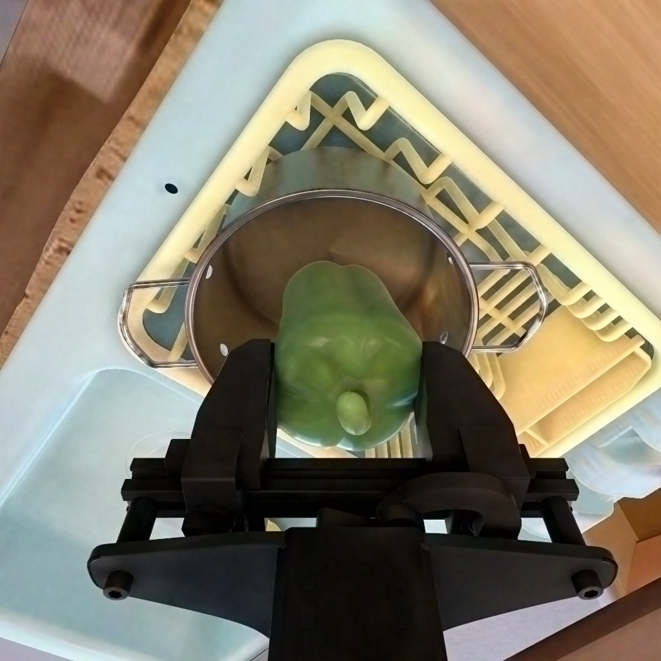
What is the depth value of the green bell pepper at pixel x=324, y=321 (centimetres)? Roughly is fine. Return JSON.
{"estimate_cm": 14}
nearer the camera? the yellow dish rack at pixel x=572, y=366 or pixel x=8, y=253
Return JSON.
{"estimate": "yellow dish rack at pixel x=572, y=366"}
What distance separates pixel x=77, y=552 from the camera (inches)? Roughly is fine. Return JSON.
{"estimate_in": 14}
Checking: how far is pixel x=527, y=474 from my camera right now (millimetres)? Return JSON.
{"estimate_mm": 112}
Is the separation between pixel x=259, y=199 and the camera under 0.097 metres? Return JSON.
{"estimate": false}
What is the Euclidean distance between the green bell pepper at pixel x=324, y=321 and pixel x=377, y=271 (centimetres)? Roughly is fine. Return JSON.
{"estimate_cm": 11}
